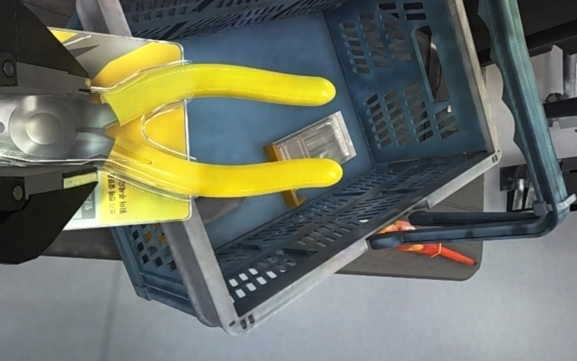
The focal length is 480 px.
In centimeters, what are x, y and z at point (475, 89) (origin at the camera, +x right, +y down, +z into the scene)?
(16.0, -7.8, 40.8)

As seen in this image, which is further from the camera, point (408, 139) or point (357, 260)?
point (408, 139)

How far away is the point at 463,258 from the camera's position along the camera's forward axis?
604 mm

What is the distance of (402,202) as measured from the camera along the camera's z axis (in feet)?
1.179

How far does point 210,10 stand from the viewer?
340 mm

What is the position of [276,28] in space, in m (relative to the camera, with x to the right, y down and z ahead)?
(-0.012, -0.149, 0.470)

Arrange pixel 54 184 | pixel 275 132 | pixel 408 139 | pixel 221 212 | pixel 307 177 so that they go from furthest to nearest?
pixel 408 139, pixel 275 132, pixel 221 212, pixel 307 177, pixel 54 184

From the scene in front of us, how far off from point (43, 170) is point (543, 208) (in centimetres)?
22.8

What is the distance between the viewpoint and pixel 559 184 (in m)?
0.242

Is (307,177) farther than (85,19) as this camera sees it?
No

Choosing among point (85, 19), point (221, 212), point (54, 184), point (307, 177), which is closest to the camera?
point (54, 184)

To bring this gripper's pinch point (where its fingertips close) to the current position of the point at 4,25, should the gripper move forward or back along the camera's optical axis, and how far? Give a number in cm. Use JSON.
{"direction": "back", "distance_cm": 4.2}

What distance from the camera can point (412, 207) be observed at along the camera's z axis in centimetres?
34.5

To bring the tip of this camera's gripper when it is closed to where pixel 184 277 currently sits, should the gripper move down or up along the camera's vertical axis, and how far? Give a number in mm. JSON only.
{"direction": "down", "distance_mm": 71}

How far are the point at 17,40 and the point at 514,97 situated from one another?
8.46 inches

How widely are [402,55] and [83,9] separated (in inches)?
16.64

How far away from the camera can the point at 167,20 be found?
12.91 inches

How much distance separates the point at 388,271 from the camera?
54.0cm

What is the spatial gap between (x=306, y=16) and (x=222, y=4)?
7.00 inches

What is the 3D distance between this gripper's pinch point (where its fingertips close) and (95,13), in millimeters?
103

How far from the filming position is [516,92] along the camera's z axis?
0.770 feet

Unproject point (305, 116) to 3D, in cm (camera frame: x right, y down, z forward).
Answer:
(1.7, -6.5, 48.3)

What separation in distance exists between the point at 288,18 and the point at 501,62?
288 millimetres

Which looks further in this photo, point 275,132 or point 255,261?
point 275,132

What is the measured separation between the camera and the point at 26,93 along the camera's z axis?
0.481ft

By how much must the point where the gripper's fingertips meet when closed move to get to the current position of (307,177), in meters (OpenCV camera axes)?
(0.086, 0.015, 0.044)

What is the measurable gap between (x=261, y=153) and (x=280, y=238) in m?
0.096
